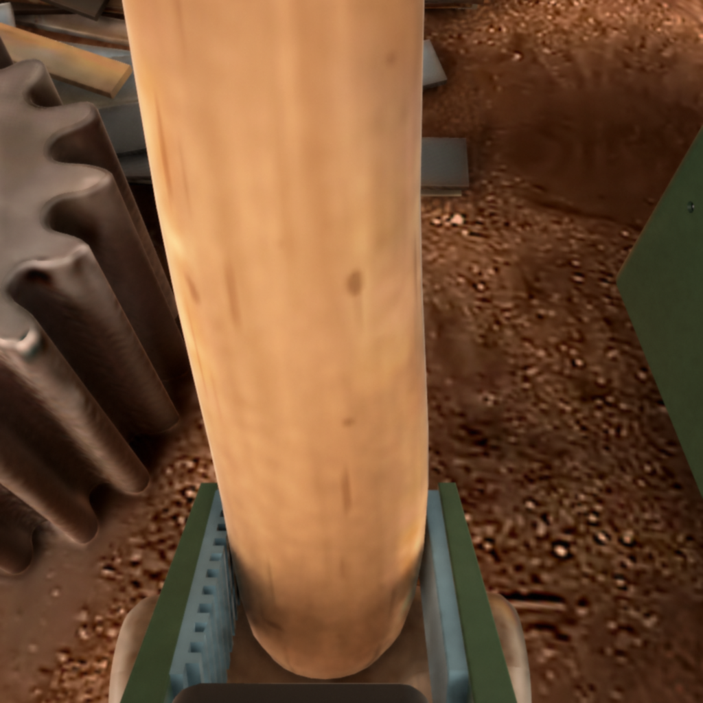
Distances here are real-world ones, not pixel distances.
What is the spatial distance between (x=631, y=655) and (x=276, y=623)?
25.6 centimetres

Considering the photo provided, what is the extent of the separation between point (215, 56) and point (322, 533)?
7.4 centimetres

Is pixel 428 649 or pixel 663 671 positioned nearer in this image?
pixel 428 649

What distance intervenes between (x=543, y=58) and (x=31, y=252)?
365 millimetres

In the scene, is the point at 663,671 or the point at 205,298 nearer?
the point at 205,298

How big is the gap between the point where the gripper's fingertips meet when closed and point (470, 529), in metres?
0.221

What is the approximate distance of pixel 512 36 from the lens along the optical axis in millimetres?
510

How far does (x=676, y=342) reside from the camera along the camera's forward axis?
31.8 centimetres

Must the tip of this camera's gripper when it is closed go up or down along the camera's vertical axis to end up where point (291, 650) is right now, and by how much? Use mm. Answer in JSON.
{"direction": "down", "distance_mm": 19}

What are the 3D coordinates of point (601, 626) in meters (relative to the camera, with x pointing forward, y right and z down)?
(0.350, 0.111, 0.122)

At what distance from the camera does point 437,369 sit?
0.406 m

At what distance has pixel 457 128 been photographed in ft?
1.566

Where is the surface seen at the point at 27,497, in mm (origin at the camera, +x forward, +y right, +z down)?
(302, -124, 56)

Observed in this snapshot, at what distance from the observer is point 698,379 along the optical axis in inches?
12.05

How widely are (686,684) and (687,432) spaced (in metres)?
0.112

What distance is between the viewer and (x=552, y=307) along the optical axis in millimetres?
422

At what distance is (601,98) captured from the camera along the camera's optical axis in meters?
0.488

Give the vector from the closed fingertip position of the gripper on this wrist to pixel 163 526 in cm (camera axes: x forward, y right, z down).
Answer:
(20.7, -8.3, 4.4)

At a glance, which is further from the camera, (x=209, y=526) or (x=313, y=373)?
(x=209, y=526)

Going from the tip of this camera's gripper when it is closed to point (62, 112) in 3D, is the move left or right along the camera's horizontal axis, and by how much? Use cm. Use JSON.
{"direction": "left", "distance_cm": 10.2}

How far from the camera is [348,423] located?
111 millimetres

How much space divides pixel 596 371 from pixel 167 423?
0.218 metres

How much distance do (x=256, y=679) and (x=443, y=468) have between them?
0.762 feet

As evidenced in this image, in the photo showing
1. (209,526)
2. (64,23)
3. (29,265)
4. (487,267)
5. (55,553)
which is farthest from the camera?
(64,23)

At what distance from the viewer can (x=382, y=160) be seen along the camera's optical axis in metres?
0.090

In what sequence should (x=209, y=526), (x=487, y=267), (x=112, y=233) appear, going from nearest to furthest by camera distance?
(x=209, y=526) → (x=112, y=233) → (x=487, y=267)

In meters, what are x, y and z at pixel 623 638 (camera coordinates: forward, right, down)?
(0.348, 0.120, 0.126)
